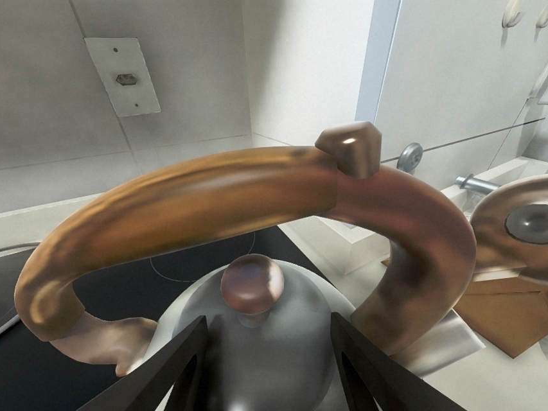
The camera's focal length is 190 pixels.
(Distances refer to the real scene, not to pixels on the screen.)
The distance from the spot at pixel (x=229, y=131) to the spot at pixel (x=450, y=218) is 0.49 metres.
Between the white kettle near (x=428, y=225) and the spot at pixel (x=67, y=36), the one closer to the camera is the white kettle near (x=428, y=225).
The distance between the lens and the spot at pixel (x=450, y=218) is 0.06 metres.
